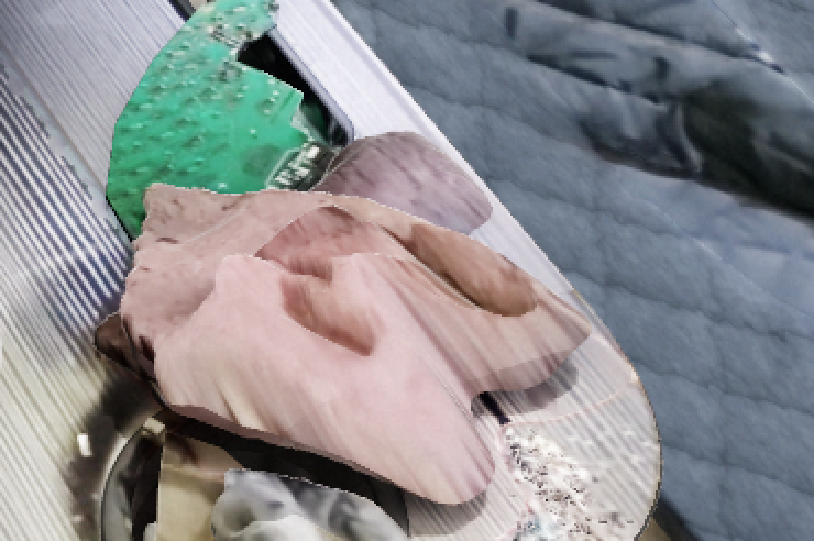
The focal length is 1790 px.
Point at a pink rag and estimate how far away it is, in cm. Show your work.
Position in the image: (205, 315)
Edges: (145, 219), (560, 364)
Span in pixels = √((560 − 145)² + (364 − 219)²) = 440 px
Physical span ≈ 13.0 cm
Distance = focal length × physical span ÷ span in pixels = 1790 × 13.0 ÷ 440 = 52.9 cm
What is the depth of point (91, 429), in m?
0.51
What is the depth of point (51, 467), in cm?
50.2
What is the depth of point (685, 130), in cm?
90.8
